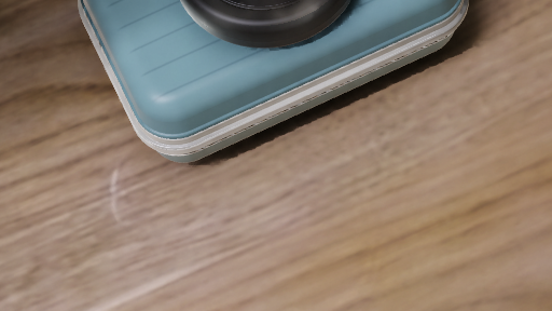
sensor-to-teal case at pixel <249, 118> distance (inches):
21.0
straight-line distance the spot at pixel <520, 131> to the teal case at pixel <249, 118> (inches):
3.7
camera-to-spot at pixel <520, 131> distance (inches):
21.8
camera range to the spot at pixel <148, 164> (inches):
22.0
Euclidean the spot at pixel <367, 188>–the spot at pixel <439, 171> (inches):
1.0
